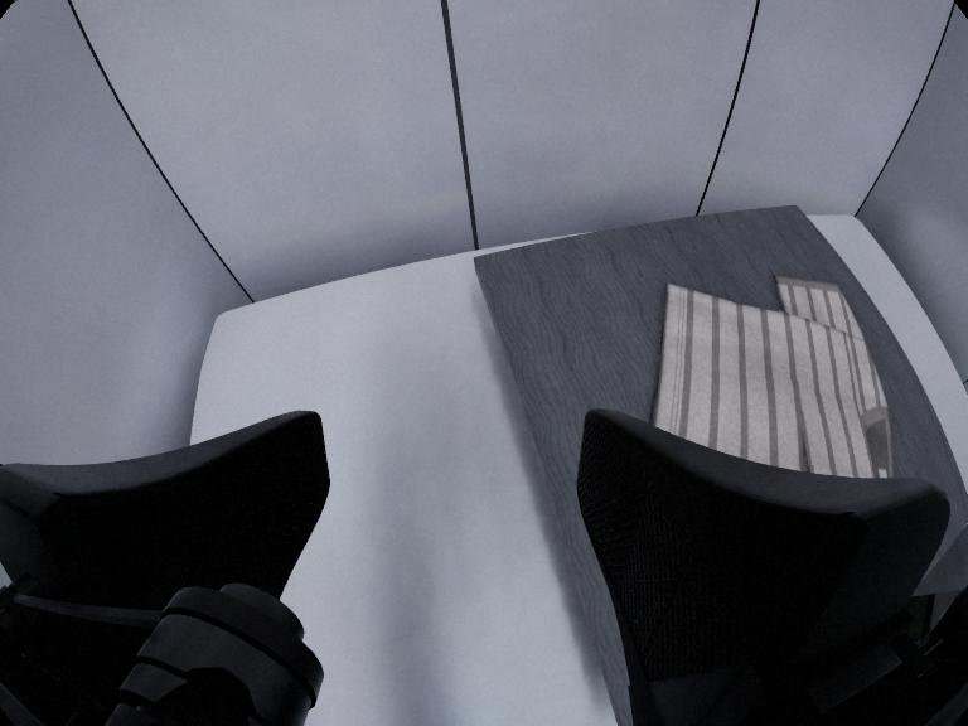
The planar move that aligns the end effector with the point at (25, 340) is 0.398 m to the left and 0.010 m up.
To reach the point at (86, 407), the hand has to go left.
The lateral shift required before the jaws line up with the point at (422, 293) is 0.069 m to the left.
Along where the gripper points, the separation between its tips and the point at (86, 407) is 0.165 m.
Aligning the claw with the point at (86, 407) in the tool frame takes 0.390 m to the left and 0.071 m down.
